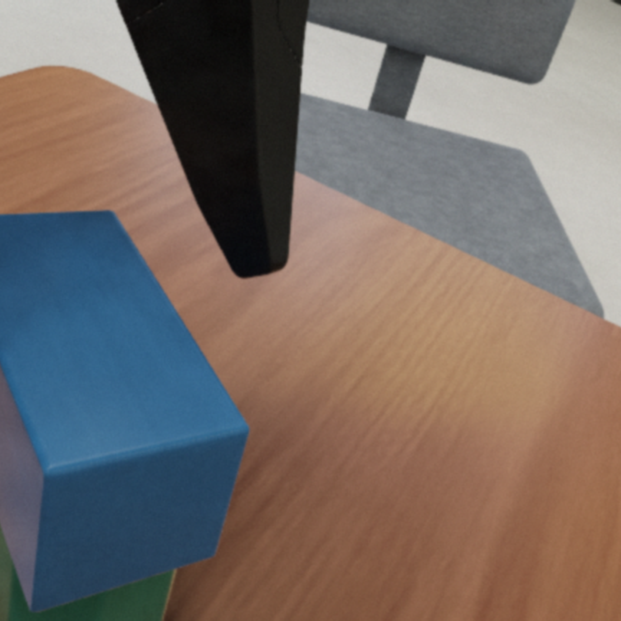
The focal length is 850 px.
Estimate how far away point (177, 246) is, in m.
0.278
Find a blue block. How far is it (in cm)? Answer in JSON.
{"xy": [78, 410], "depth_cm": 11.4}
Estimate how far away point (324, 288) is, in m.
0.286
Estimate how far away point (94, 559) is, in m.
0.119
